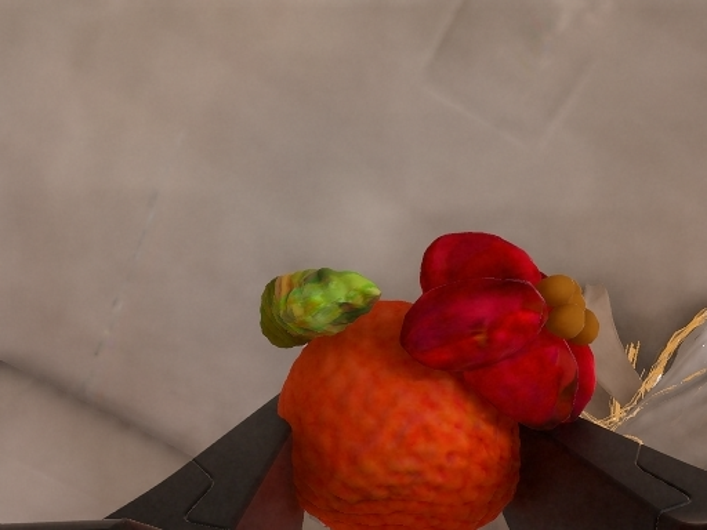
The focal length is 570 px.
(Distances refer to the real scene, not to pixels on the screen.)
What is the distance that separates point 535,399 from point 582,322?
13 mm

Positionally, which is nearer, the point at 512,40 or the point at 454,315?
the point at 454,315

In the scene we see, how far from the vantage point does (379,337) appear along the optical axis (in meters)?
0.085

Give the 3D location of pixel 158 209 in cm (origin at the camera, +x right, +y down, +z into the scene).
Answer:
(-5.3, -1.5, 15.3)

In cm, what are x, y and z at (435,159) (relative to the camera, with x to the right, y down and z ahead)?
(2.1, -2.7, 14.3)

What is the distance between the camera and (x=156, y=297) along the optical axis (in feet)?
0.532

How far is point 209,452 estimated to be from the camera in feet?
0.247

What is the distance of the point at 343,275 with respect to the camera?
82 mm

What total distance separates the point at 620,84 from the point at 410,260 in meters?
0.066

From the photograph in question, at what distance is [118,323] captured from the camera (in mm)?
166

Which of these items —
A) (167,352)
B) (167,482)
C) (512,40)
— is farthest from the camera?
(167,352)

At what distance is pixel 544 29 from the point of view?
0.133 meters

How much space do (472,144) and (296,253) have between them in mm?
54

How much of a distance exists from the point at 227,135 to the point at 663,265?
11.7cm

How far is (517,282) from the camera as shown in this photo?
77 millimetres

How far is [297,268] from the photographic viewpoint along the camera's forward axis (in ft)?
0.510

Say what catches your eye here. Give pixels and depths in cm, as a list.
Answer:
- orange fruit charm [363,423]: 7.7 cm

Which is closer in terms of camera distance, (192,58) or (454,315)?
(454,315)
